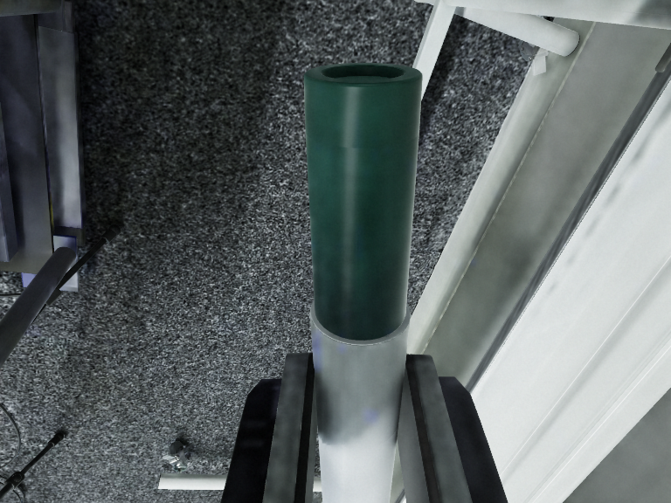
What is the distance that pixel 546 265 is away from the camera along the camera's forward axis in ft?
0.640

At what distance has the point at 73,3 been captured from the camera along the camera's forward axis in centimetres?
66.0

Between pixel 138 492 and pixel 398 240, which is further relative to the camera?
pixel 138 492

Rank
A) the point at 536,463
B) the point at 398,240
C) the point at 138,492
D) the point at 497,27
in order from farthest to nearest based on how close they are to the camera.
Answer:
the point at 138,492 → the point at 497,27 → the point at 536,463 → the point at 398,240

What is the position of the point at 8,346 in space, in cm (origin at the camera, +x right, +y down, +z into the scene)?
(-45.8, 13.3, 59.7)

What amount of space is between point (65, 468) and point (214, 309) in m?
0.719

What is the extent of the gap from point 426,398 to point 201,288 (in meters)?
0.945

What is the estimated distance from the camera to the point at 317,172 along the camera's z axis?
61 millimetres

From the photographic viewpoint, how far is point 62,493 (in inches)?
50.27

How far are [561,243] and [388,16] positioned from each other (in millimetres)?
676

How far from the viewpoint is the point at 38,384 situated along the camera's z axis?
104.5cm

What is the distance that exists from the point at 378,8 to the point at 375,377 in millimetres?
783

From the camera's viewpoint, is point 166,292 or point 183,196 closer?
point 183,196

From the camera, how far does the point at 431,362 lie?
8.9 centimetres

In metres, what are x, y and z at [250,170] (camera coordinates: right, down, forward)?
(-0.168, -0.159, 0.840)

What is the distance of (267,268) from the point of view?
3.168 feet

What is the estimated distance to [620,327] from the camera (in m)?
0.234
